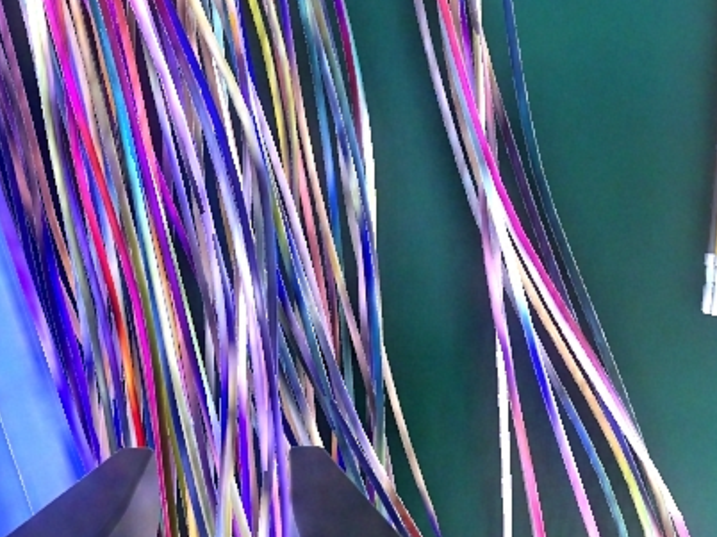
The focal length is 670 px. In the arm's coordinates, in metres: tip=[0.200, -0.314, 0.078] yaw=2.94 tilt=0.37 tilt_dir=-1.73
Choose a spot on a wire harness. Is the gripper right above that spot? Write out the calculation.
Wire harness: pixel (193, 446)
Spot straight below the gripper: (234, 423)
Gap right in the image ≈ -0.007 m
Gap up in the image ≈ -0.007 m
Image right, in the arm's axes = (cos(yaw), sin(yaw)) = (cos(2.94), sin(2.94)) = (-0.980, 0.200)
Image up, in the arm's axes = (-sin(yaw), cos(yaw)) = (-0.200, -0.980)
Move = gap right × image right + gap up × image up = -0.007 × (-0.980, 0.200) + (-0.007) × (-0.200, -0.980) = (0.008, 0.005) m
Goal = tip + move = (0.200, -0.314) + (0.008, 0.005) = (0.208, -0.309) m
Distance to move = √(0.008² + 0.005²) = 0.009 m
Lined up (within 0.02 m)? 0.009 < 0.02, so yes
